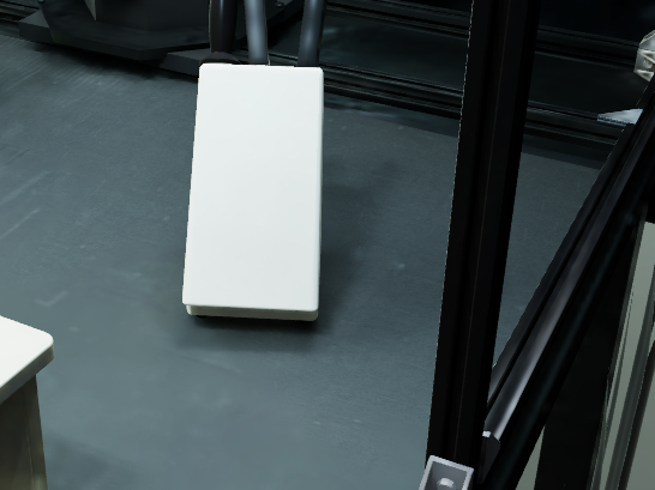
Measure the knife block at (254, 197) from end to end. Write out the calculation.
True size ≈ 14.3 cm
Edges: (249, 317), (261, 64)
Apparent size = √((261 - 249)² + (317 - 64)²) = 253 px
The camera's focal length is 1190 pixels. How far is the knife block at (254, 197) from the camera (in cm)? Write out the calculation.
Distance from the camera = focal length · true size / apparent size = 1190 · 14.3 / 253 = 67.3 cm
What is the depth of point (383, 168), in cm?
85.2
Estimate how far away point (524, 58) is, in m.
0.42
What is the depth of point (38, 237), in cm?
76.3
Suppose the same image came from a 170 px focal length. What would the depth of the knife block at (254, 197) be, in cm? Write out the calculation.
Distance from the camera = focal length · true size / apparent size = 170 · 14.3 / 253 = 9.6 cm
